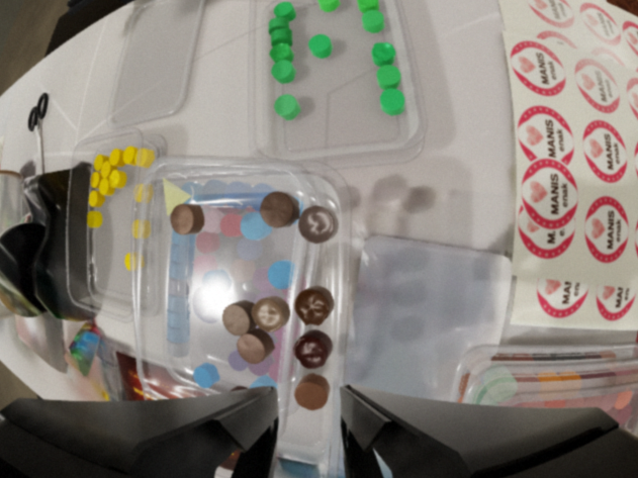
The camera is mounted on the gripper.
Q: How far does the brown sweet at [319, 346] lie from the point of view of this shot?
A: 0.143 m
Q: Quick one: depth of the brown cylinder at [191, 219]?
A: 0.158 m
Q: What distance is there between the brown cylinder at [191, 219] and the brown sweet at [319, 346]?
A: 0.094 m
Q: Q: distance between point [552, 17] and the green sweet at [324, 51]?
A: 0.218 m
